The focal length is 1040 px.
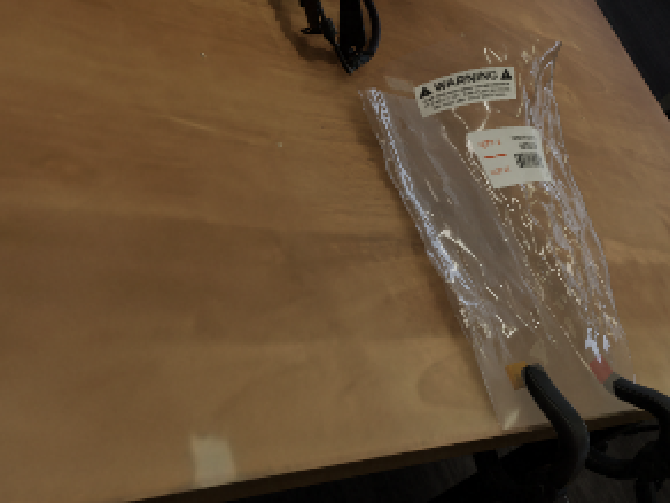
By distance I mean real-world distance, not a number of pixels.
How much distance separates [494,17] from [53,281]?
0.734 metres

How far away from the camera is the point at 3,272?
481 mm

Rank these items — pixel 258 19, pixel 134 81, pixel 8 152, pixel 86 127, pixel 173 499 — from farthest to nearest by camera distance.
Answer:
pixel 258 19 > pixel 134 81 > pixel 86 127 > pixel 8 152 > pixel 173 499

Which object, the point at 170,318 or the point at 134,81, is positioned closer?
the point at 170,318

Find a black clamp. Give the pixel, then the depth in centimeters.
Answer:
(641,467), 79.7 centimeters

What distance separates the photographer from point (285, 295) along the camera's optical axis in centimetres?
60.7

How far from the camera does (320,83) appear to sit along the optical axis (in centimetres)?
77.1

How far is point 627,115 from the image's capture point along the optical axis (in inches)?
48.66

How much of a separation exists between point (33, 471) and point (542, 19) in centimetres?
94.1

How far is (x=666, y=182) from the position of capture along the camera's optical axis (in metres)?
1.196

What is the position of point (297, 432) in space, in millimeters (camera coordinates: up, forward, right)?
(-94, 551, -19)

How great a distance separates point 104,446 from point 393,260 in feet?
0.945

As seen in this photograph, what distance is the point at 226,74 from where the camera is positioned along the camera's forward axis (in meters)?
0.693

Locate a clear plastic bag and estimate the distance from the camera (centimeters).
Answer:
(542, 249), 73.1 centimeters

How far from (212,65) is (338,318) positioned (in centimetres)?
19.2

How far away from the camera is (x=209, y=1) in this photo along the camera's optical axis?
28.75 inches

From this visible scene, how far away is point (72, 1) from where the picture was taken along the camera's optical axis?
2.049 ft

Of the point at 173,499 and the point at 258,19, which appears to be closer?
the point at 173,499

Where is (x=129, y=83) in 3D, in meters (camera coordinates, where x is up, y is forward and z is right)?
(0.099, 0.618, -0.121)
